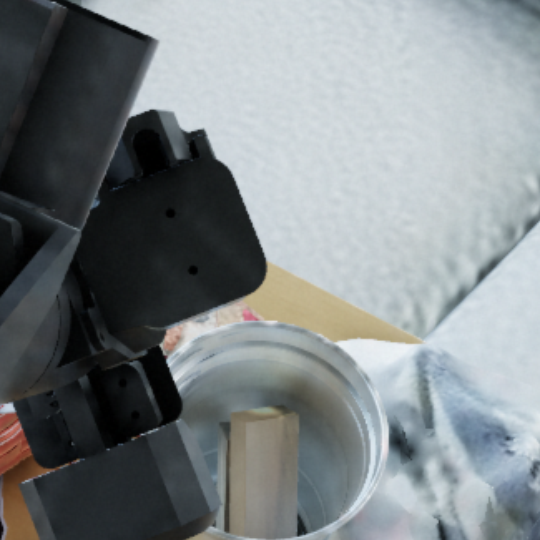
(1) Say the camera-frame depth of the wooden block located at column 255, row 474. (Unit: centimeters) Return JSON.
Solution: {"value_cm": 68.3}
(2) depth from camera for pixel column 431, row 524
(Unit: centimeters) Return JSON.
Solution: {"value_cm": 71.0}
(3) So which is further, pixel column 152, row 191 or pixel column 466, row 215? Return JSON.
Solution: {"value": "pixel column 466, row 215"}
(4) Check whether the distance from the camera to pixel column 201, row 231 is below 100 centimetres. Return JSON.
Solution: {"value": true}
